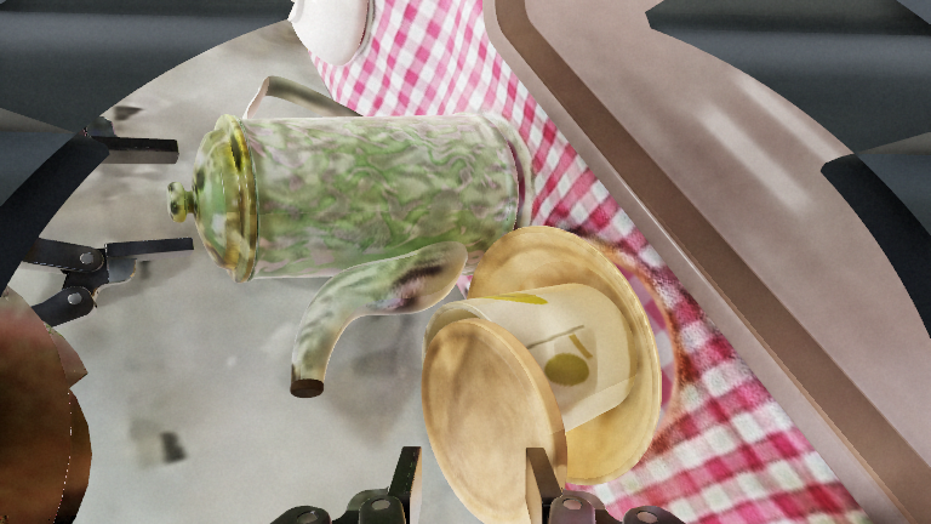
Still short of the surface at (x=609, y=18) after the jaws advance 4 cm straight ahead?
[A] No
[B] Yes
[B] Yes
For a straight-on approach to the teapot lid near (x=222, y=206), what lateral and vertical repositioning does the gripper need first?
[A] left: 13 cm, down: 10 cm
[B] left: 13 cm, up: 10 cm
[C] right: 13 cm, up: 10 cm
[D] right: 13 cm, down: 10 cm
[B] left: 13 cm, up: 10 cm
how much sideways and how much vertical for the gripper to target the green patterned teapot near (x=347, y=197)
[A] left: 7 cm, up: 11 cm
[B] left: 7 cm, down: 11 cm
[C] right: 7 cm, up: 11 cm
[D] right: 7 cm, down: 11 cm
[A] left: 7 cm, up: 11 cm
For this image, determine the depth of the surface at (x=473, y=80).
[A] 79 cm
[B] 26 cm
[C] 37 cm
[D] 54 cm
[C] 37 cm
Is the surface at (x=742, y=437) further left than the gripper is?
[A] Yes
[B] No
[B] No
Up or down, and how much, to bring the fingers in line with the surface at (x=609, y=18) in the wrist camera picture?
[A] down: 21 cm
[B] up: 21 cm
[B] up: 21 cm
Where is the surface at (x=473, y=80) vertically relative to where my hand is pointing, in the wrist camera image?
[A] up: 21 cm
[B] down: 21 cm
[A] up: 21 cm
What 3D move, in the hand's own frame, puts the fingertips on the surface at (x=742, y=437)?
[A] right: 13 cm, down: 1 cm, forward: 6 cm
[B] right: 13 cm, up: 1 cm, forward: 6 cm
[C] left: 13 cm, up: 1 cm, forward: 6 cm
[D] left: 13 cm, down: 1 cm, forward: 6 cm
[A] right: 13 cm, down: 1 cm, forward: 6 cm
